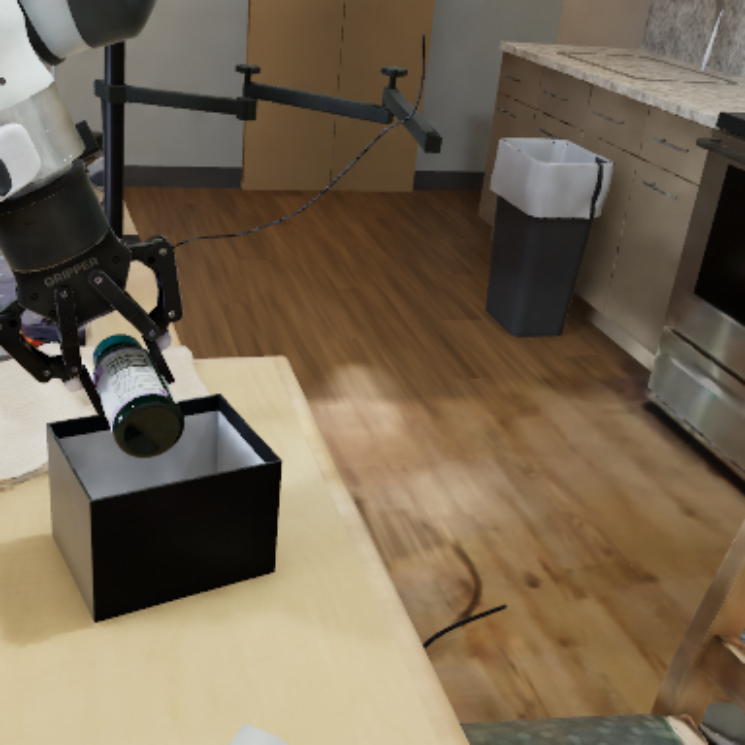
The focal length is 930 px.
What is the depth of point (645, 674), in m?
1.80
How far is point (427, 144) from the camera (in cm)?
111.8
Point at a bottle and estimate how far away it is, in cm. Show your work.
Pixel: (148, 423)
Edges: (106, 416), (168, 385)
Apparent size = √((168 - 106)² + (416 - 385)²) = 69 px
Actual size ≈ 4.9 cm
Distance from the camera = focal length · actual size / apparent size = 930 · 4.9 / 69 = 66.0 cm
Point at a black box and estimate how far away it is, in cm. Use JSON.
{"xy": [121, 544], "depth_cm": 67.9}
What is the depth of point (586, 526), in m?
2.23
